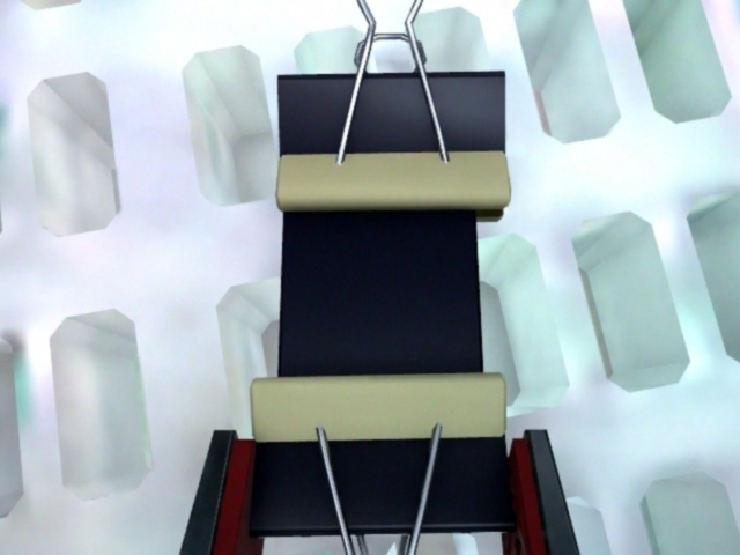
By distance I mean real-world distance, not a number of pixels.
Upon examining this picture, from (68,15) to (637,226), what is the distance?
0.147 meters

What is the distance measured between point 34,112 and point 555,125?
0.468 ft

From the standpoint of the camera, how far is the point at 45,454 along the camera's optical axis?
14.8 cm

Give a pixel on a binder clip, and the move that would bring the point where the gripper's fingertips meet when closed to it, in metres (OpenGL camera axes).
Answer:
(372, 423), offset (-0.001, 0.009, 0.006)

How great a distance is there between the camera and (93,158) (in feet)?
0.650

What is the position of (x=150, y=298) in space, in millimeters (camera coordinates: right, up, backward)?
(-49, -5, -154)

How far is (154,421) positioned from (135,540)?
2.4 centimetres

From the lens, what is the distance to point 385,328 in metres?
0.118

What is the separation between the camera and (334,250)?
0.122 m

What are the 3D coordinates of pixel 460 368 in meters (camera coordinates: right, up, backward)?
(0.015, -0.015, -0.116)

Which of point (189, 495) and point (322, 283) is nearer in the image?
point (322, 283)

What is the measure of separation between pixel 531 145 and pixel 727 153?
4.6 cm

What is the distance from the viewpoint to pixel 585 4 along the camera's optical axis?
16.9 cm

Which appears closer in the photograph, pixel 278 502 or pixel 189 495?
pixel 278 502

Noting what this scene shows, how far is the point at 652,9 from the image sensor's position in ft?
0.601

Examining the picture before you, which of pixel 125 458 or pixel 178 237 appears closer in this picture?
pixel 178 237

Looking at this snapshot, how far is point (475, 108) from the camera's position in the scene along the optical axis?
0.123 metres

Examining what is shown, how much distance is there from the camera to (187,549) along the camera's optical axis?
0.096 metres
